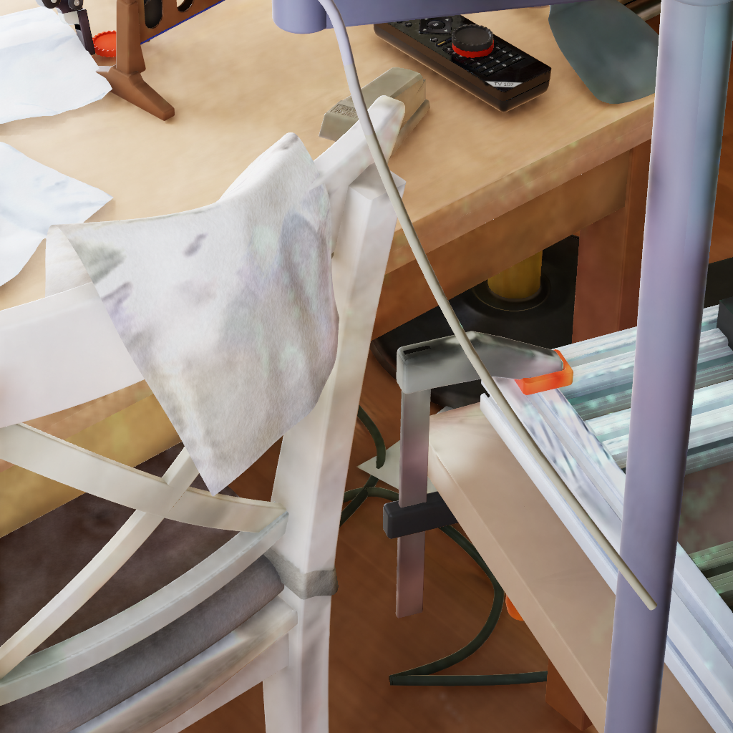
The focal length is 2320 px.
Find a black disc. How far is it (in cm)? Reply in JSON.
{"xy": [465, 36], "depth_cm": 184.1}
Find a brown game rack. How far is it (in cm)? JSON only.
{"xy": [134, 28], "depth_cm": 179.9}
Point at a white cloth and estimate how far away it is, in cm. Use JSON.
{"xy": [211, 376], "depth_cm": 141.1}
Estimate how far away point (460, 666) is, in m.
2.38
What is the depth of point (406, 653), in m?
2.39
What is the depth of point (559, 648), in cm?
140.8
